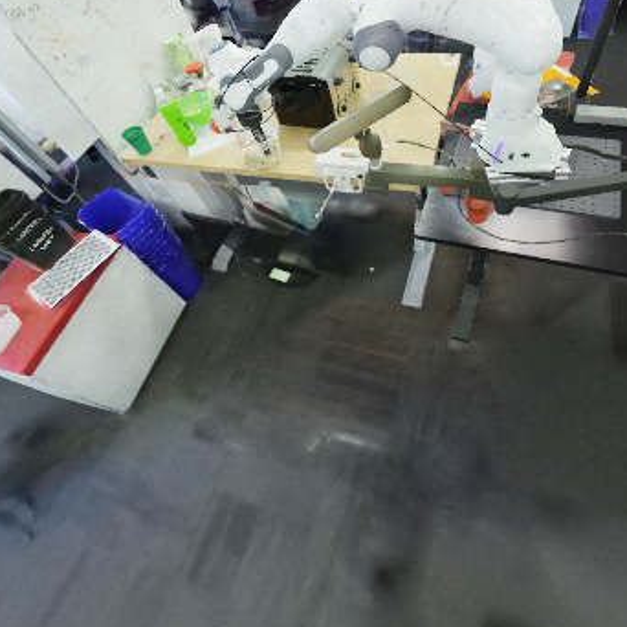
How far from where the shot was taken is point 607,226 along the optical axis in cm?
87.6

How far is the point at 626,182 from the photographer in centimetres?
51.2

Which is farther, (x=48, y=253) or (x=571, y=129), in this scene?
(x=48, y=253)

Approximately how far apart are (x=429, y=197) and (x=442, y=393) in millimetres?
818

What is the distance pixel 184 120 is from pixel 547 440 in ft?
5.66

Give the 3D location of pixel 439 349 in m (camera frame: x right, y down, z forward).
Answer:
(0.545, 0.133, 1.599)

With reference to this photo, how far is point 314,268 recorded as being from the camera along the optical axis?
195.2cm

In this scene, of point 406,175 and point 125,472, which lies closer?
point 406,175

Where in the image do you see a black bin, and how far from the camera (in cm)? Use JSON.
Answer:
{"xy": [33, 250], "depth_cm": 147.7}

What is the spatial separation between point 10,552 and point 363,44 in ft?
6.93

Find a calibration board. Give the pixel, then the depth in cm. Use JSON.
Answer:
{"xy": [65, 270], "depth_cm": 152.6}

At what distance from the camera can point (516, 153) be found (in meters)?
0.92

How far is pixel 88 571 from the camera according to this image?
1.60m

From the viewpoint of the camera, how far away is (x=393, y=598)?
1302 millimetres

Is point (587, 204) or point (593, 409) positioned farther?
point (593, 409)

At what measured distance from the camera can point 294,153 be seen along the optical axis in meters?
1.27

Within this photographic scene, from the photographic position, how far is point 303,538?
4.747 feet

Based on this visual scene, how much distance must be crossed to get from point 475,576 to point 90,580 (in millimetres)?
1321

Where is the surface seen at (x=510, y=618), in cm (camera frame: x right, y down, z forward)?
(59.8, 88.6, 119.6)
